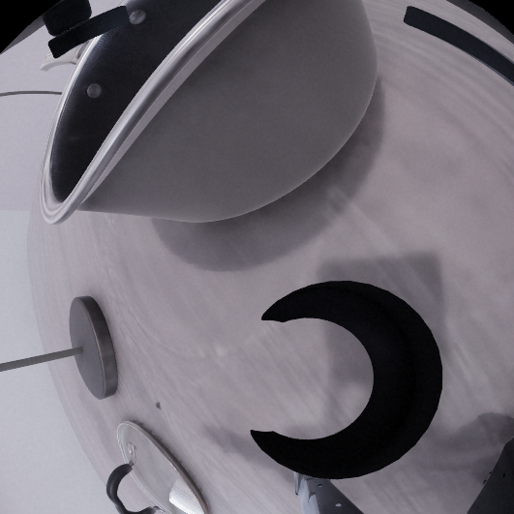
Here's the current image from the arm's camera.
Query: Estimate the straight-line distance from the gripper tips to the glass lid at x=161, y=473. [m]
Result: 0.158
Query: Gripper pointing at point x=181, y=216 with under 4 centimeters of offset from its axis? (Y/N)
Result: N
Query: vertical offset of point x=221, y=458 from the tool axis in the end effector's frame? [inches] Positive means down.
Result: 2.1
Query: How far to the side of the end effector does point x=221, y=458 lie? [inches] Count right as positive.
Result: -1.1
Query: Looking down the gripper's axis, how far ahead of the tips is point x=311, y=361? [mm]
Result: 31
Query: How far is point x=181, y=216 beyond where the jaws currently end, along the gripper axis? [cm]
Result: 1.4
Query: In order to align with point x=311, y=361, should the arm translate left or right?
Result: right
